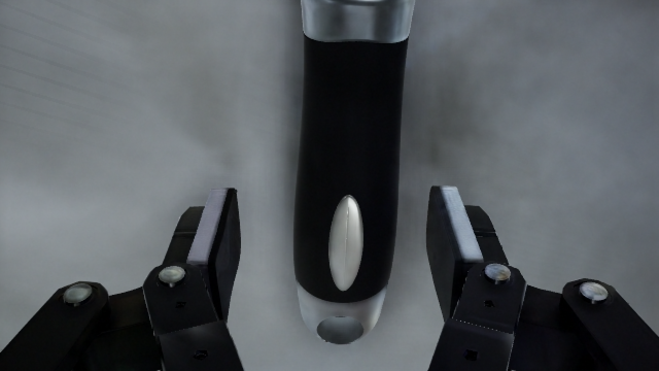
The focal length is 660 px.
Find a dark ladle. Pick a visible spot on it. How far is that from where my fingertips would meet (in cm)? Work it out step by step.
Where the fingertips would meet: at (333, 208), depth: about 18.7 cm
Dark ladle: at (358, 196), depth: about 16.4 cm
Ahead = object depth - fingertip depth = 16.4 - 18.7 = -2.3 cm
Right of the fingertips: about 0.6 cm
Down from the fingertips: about -0.4 cm
Distance = sqrt(ahead^2 + right^2 + down^2) = sqrt((-2.3)^2 + 0.6^2 + (-0.4)^2) = 2.4 cm
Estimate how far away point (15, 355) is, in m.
0.120
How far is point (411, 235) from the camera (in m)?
0.209
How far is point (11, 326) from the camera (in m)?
0.236
